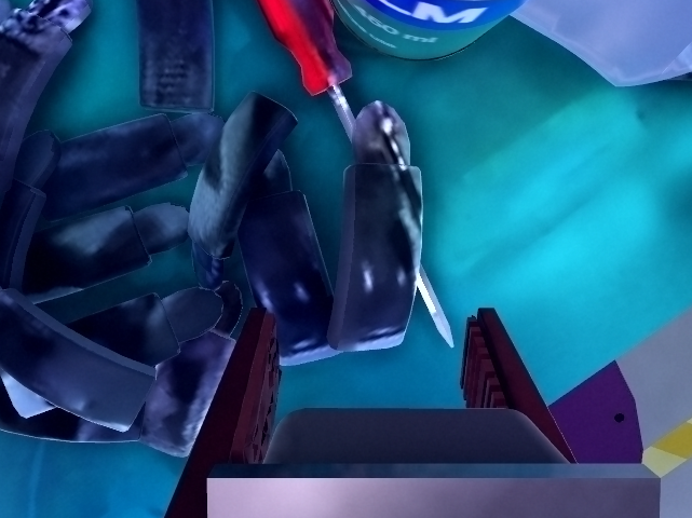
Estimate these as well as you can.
How far does the spot at pixel (279, 144) lie from the point of view of this shot (inches)? Round it.
Depth: 7 in.

Judging from the image, how far is the spot at pixel (572, 432) from the grey headphone component at (383, 138) (inches)? Round it.
My estimate is 25 in.

Where along the depth axis is the spot at pixel (163, 77), counting from the camera (inches)? Round it.
8 in, roughly.

Okay, the grey headphone component at (383, 138) versus the spot at pixel (494, 394): which one's closer to the camera?
Should be the spot at pixel (494, 394).

What's the length of the vector from the spot at pixel (494, 394) to the spot at pixel (310, 259) (inches)? Round it.
Around 4 in, point to point.

